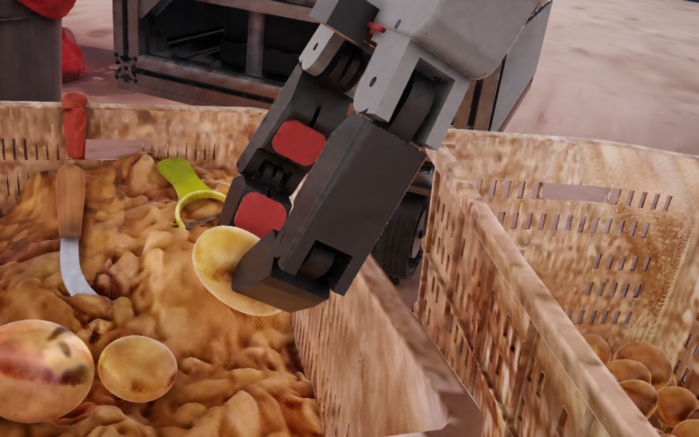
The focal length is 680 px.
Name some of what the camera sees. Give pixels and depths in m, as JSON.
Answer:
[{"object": "potato", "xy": [122, 362], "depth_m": 0.503}, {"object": "green peeler", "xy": [187, 183], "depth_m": 0.686}, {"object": "curved silver knife", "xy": [65, 186], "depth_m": 0.660}]

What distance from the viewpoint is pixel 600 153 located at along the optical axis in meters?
0.72

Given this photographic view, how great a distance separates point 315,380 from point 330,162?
267 millimetres

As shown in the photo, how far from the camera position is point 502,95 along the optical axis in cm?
80.0

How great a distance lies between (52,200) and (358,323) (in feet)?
1.30

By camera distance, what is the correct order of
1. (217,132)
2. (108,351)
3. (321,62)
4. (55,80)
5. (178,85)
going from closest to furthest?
1. (321,62)
2. (108,351)
3. (217,132)
4. (178,85)
5. (55,80)

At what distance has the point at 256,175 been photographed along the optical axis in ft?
1.62

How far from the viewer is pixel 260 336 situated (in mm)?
613

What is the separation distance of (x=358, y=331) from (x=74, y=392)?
0.679 ft

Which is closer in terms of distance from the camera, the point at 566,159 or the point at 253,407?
the point at 253,407

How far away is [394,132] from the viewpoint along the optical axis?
343 mm

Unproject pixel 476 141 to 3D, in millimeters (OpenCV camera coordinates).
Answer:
(130, -79, 692)

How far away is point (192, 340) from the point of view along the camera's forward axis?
0.58 m

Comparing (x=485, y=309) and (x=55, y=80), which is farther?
(x=55, y=80)

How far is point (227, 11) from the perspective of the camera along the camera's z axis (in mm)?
1068

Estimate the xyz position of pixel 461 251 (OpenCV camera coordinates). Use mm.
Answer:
(99, 29, 598)

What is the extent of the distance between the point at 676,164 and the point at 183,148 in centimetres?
53.9

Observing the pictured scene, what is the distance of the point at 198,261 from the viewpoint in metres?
0.42
